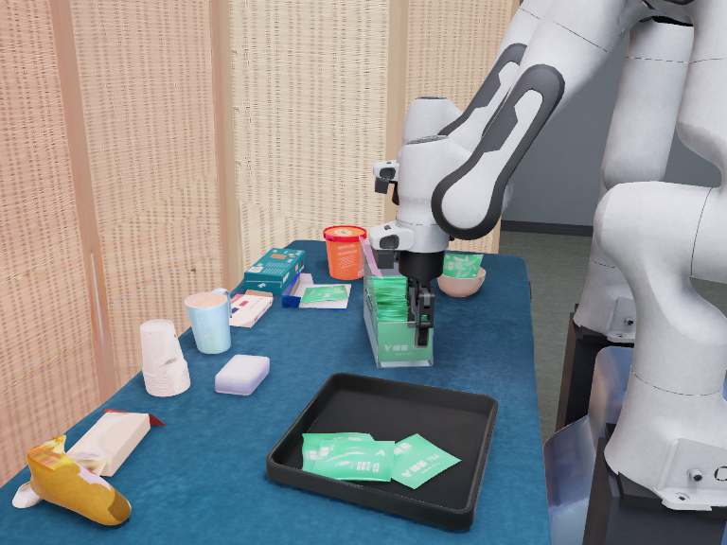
In this picture, how far from the camera is the black tray at (x=345, y=402) (m)?

About 1.05 meters.

For this image, determine the depth of the spot at pixel (x=276, y=219). In m, please.

About 2.15 meters.

Which is further off, the spot at pixel (x=195, y=155) or the cream bowl at (x=463, y=287)?

The spot at pixel (x=195, y=155).

what depth is the green packet at (x=416, y=462) at
In m, please.

About 0.89 meters.

How do the yellow snack package at (x=86, y=486) and the light blue pitcher at (x=218, y=309) compare, which is closer to the camera?

The yellow snack package.

Say the depth of the spot at pixel (x=128, y=114). In m, please.

About 1.81 meters.

